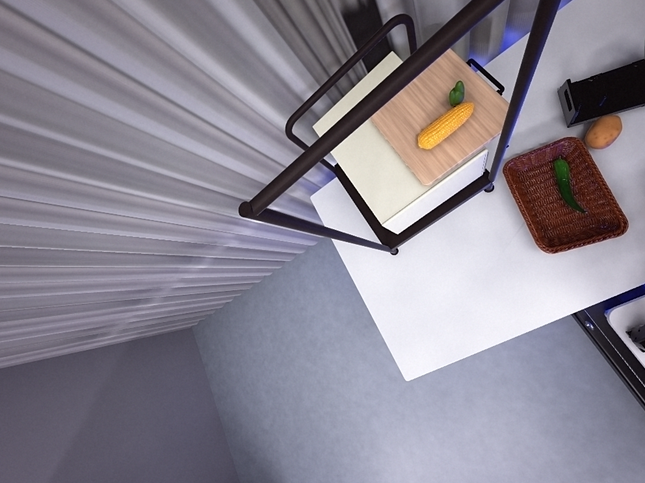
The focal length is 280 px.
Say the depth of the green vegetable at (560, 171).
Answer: Around 30.9 inches.
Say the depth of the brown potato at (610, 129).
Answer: Around 28.7 inches.
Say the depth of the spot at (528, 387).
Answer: Around 55.5 inches.
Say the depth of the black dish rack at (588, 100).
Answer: Around 31.4 inches.
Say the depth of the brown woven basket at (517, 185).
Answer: Around 32.6 inches.
